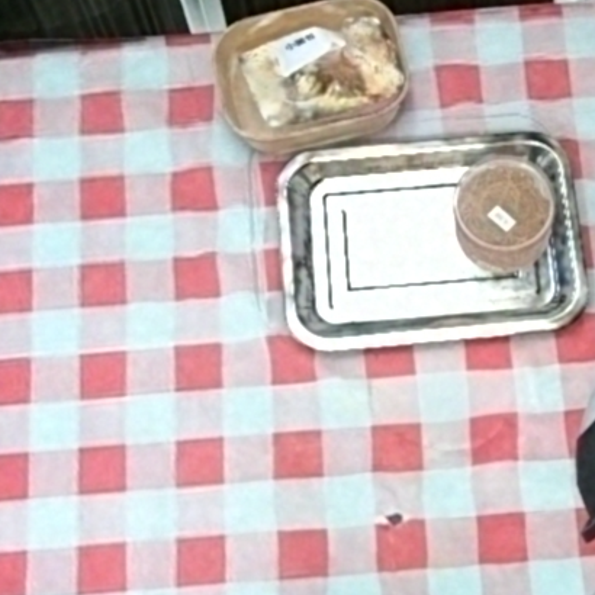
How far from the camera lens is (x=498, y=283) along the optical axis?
4.616 ft

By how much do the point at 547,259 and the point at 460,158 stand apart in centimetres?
11.7

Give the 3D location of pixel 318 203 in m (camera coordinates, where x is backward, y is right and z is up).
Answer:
(-1.446, 0.018, 0.082)

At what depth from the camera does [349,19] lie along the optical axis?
1462 millimetres

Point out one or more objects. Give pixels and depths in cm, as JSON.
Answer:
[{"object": "metal tray", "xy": [346, 224], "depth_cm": 143.8}, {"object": "clear plastic bag", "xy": [369, 84], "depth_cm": 142.3}]

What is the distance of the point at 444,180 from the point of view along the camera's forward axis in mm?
1442

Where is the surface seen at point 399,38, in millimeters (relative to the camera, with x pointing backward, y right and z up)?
(-1432, 89, 226)

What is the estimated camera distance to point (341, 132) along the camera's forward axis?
144.3cm

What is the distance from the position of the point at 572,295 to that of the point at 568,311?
0.015m

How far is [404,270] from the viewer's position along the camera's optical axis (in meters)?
1.420

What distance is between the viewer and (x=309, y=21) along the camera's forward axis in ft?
4.818

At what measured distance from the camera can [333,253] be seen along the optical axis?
1430 millimetres

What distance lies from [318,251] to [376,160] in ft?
0.312

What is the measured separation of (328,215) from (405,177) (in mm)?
76

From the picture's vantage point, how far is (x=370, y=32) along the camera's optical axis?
1.450 m
